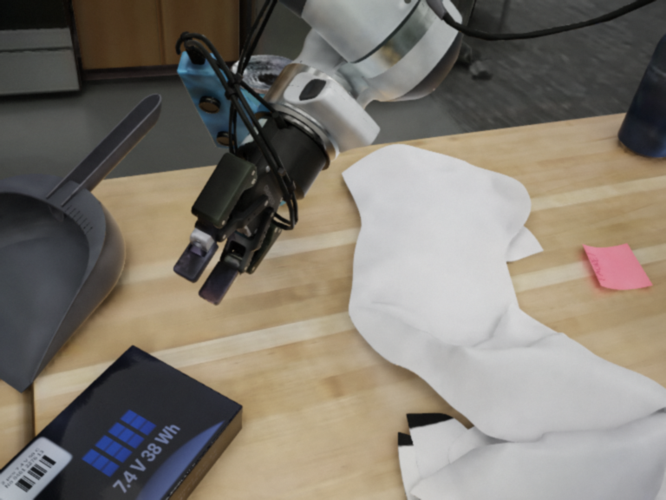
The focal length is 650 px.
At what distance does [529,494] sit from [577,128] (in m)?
0.714

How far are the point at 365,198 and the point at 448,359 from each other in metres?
0.309

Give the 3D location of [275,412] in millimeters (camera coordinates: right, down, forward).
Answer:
(-56, 157, 624)

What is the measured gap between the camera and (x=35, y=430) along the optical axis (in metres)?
0.586

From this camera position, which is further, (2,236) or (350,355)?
(2,236)

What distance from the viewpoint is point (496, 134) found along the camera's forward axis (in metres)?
1.047

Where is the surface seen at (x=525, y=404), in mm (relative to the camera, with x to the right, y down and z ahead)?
(178, 143, 598)

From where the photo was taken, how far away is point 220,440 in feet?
1.868

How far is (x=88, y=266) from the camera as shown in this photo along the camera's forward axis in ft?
2.135

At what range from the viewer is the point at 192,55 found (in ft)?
1.781

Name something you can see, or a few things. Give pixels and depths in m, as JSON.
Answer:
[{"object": "pink sticky note", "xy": [605, 265], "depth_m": 0.830}, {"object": "dark box", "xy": [198, 476], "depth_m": 0.555}, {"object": "white linen", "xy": [542, 405], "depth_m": 0.594}, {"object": "grey dustpan", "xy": [42, 294], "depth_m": 0.701}]

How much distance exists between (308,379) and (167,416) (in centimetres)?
14.9

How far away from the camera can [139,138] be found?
75.4 cm

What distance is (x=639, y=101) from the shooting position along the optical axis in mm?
1000

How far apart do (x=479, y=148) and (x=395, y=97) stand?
47.0 centimetres

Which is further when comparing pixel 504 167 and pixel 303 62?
pixel 504 167

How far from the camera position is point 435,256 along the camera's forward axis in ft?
2.527

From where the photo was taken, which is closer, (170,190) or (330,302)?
(330,302)
